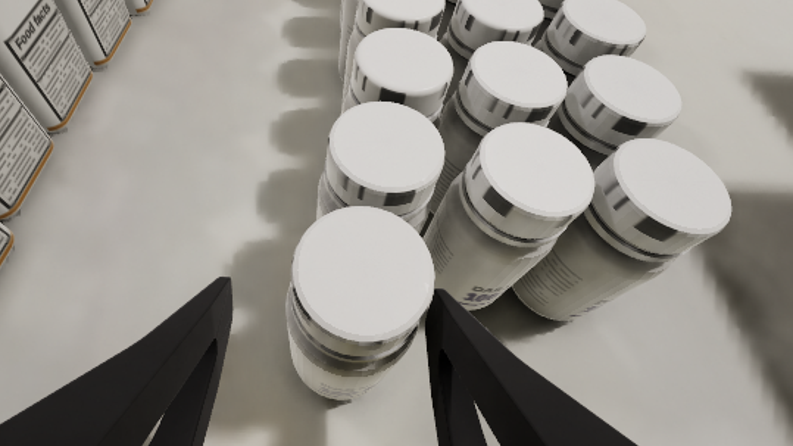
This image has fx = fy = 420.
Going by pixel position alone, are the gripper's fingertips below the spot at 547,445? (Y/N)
N.
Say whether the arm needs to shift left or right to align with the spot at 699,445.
It's right for the spot at 699,445.
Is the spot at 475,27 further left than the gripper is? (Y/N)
N
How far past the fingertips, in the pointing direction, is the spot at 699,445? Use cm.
Approx. 0.5 centimetres.
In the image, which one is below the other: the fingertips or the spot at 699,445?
The spot at 699,445 appears below the fingertips in the image.
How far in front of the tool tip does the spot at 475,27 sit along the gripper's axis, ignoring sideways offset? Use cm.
Around 8.7 centimetres forward.
